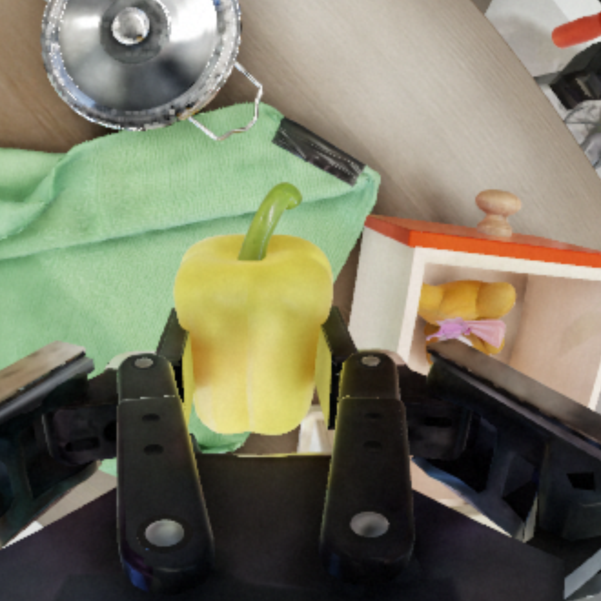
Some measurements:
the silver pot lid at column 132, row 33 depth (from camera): 20.5 cm
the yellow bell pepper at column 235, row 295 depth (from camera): 13.3 cm
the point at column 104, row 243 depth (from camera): 27.1 cm
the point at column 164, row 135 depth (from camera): 25.2 cm
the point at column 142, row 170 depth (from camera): 25.6 cm
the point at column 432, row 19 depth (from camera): 25.3 cm
